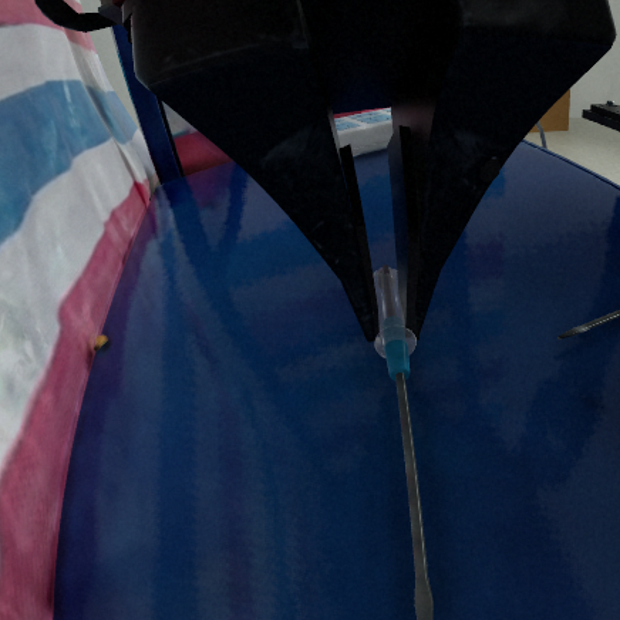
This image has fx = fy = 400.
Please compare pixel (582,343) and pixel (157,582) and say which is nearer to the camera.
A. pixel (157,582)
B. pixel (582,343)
A
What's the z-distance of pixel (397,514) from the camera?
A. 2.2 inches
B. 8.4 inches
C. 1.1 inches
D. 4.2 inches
D
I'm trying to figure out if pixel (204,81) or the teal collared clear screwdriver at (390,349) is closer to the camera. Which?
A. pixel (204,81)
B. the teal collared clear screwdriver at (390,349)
A
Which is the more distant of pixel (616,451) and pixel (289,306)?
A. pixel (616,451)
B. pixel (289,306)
B
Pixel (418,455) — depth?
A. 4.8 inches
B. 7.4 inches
A
